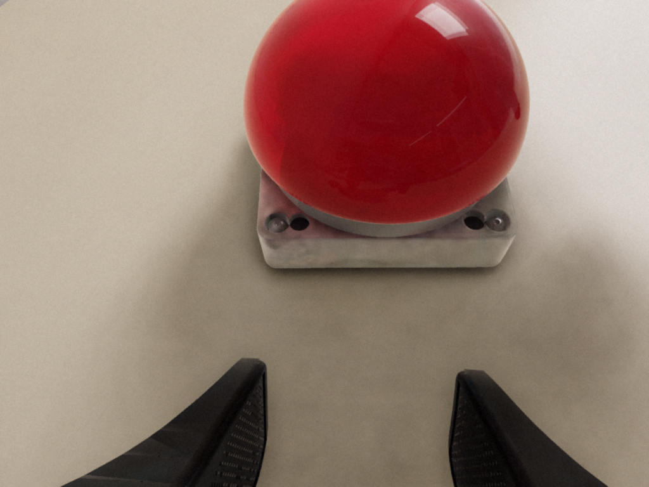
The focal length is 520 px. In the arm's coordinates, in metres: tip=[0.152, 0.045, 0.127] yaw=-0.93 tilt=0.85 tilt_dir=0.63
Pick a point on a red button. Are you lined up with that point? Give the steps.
Red button: at (353, 130)
Spot straight below the gripper: (355, 432)
Offset right in the image ≈ -0.006 m
Offset up in the image ≈ 0.063 m
Image right, in the arm's axes = (cos(yaw), sin(yaw)) = (cos(-0.93), sin(-0.93)) = (0.598, -0.802)
Image up, in the arm's axes = (-sin(yaw), cos(yaw)) = (0.802, 0.598)
Move = offset right × image right + offset up × image up = -0.006 × (0.598, -0.802) + 0.063 × (0.802, 0.598) = (0.047, 0.042) m
Target = tip + move = (0.152, 0.045) + (0.047, 0.042) = (0.199, 0.087) m
Distance to move = √(0.047² + 0.042²) = 0.063 m
Lined up (within 0.02 m)? 0.063 ≥ 0.02, so no
